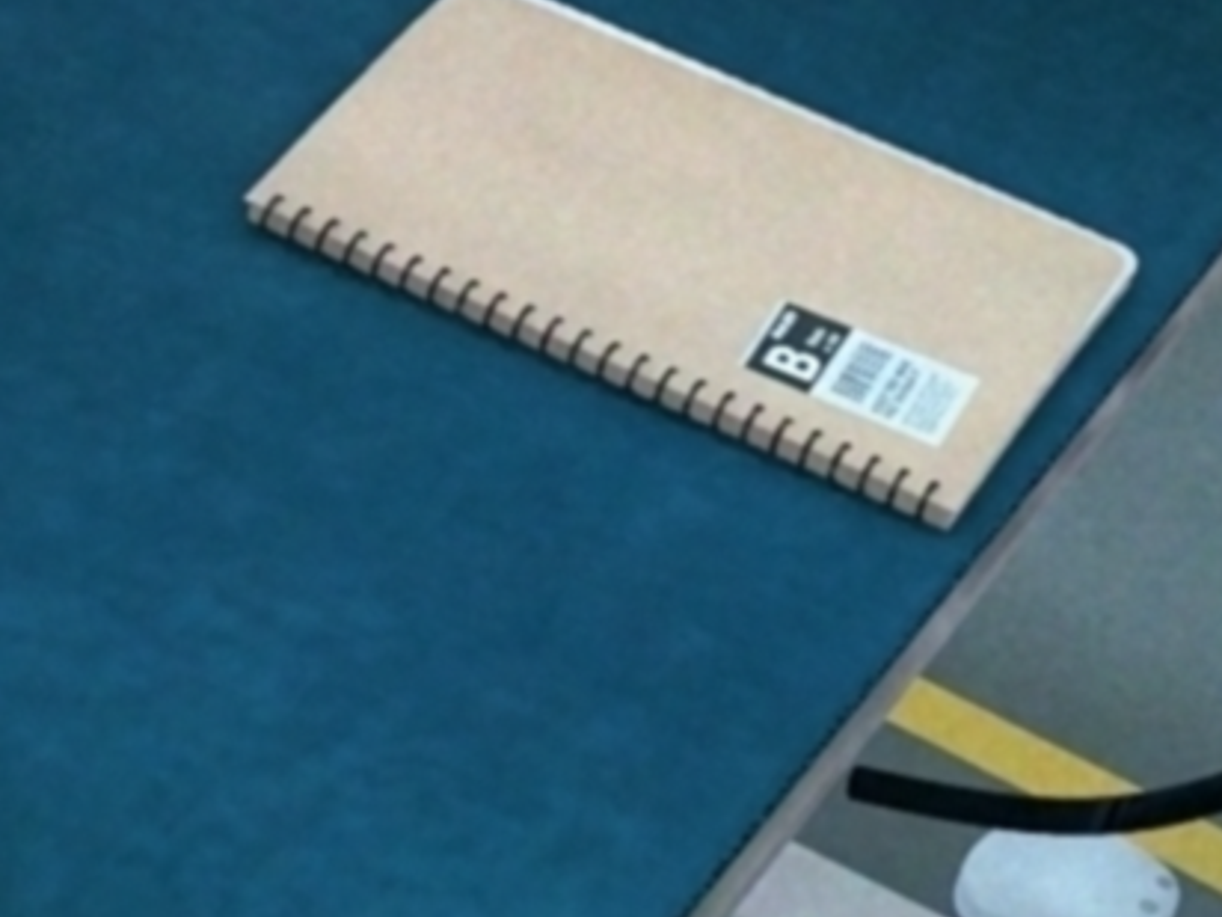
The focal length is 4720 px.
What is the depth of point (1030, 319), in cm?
129.0
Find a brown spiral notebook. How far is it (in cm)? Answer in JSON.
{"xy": [508, 161], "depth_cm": 130.0}
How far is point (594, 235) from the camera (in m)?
1.28
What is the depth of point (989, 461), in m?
1.24
